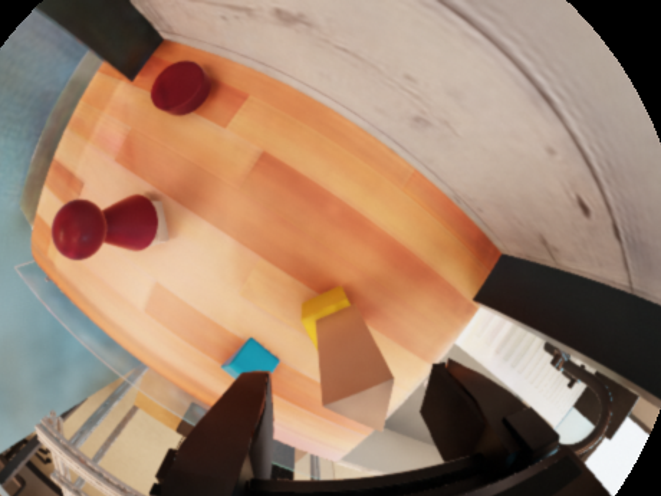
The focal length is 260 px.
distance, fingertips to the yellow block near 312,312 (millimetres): 72
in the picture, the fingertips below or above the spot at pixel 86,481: above
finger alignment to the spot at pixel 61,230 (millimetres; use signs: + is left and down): [128, -58]
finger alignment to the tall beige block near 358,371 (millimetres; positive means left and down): [-2, -4]
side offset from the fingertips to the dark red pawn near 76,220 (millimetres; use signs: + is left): 120
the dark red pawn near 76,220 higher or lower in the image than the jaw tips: higher
